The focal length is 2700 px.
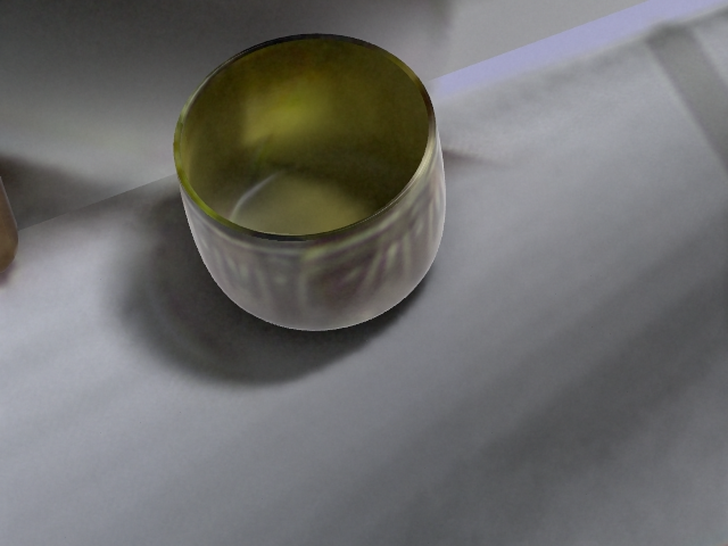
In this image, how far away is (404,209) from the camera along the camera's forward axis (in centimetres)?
52.7

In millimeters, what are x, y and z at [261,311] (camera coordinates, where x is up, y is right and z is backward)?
(-8, -21, -545)

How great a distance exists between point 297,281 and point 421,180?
0.032m

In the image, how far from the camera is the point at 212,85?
548 millimetres

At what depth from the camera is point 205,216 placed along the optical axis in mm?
529

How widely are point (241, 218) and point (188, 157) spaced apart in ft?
0.086

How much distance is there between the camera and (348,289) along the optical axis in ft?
1.755

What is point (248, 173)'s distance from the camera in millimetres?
572

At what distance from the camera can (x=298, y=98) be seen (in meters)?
0.565

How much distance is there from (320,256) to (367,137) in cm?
5.4

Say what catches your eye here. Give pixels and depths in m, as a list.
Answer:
- cup (350, 206): 0.568 m

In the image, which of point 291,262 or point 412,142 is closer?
point 291,262

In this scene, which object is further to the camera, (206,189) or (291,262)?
(206,189)

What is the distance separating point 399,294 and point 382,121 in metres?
0.041

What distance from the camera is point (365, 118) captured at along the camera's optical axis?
567 millimetres

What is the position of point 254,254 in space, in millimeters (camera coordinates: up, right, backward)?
(4, -21, -527)

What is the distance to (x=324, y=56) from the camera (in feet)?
1.819
